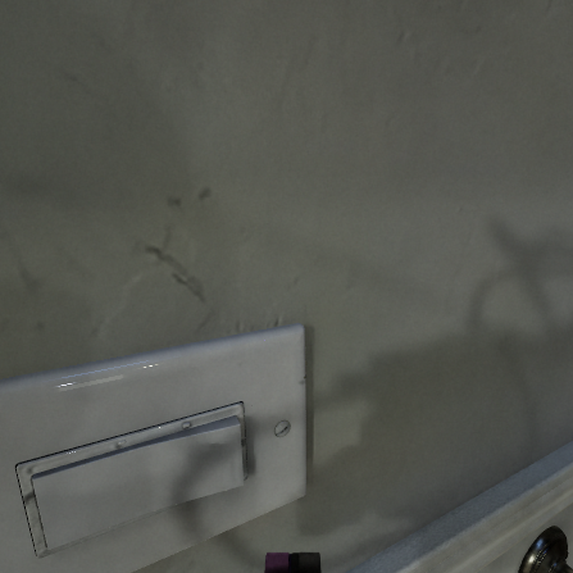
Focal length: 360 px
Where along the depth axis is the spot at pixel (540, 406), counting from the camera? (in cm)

~25 cm

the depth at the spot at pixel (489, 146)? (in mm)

~168 mm

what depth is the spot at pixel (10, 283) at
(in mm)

~98 mm

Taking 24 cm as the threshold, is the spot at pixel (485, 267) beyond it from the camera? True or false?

false

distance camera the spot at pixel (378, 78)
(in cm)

~13 cm

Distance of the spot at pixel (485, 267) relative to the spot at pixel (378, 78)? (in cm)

~11 cm

